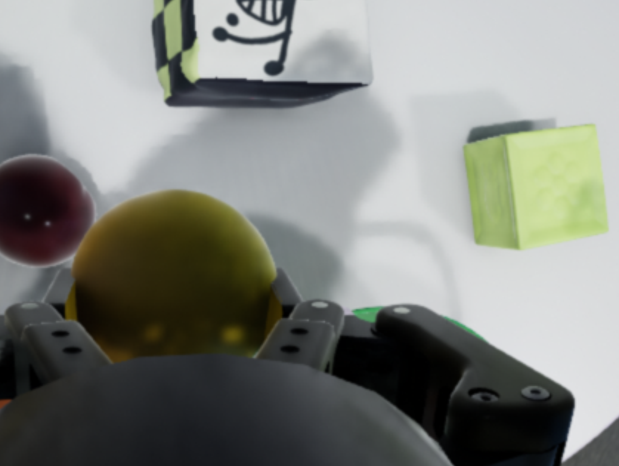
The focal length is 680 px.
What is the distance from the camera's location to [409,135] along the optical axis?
14.04 inches

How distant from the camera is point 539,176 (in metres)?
0.314

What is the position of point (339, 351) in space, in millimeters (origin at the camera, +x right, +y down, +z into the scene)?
(7, 27, 155)

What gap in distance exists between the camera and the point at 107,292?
167 mm

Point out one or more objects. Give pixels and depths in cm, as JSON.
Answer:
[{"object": "dark plum", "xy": [52, 198], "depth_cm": 27.8}, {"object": "light green cube", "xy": [560, 196], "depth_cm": 31.7}]

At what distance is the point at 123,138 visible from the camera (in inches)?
13.00

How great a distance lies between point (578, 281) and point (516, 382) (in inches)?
11.17

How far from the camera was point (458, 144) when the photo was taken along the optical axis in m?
0.362

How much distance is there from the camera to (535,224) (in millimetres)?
315

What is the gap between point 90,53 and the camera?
0.326 meters

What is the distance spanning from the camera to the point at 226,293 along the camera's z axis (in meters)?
0.171

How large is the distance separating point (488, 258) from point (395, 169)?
2.85 inches

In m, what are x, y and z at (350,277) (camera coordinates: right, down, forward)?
(0.022, 0.023, 0.353)
